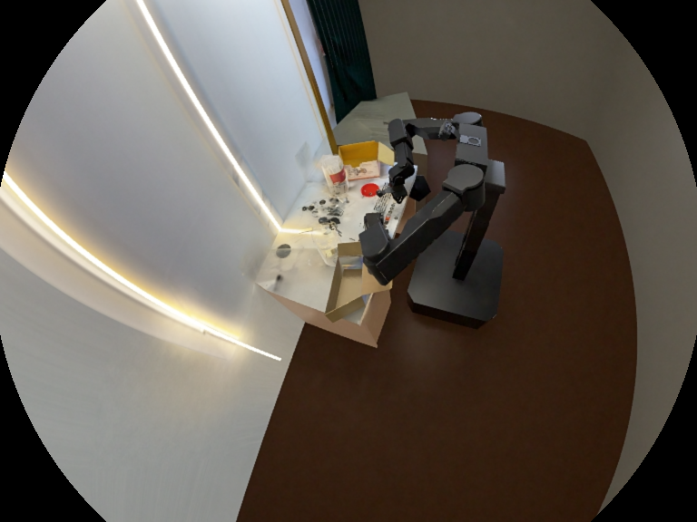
If I'm looking through this camera, how far away is the plain clear jar located at (328, 247) (cm)? Answer in JSON.
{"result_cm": 99.2}
I'd like to know how much farther pixel (414, 294) is than pixel (404, 234) from where the camera is. In cm, please. Answer in JSON.
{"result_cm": 84.3}
Okay, pixel (360, 278) versus pixel (446, 250): which one's closer to the camera? Answer in JSON.
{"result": "pixel (360, 278)"}
Give the 3D distance separating pixel (404, 234) and the plain clear jar located at (328, 247). In cm, please. Answer in JSON.
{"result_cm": 40.9}
Length of the straight line joining pixel (414, 294) and pixel (344, 256) (cm)? Answer in JSON.
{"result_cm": 68.4}
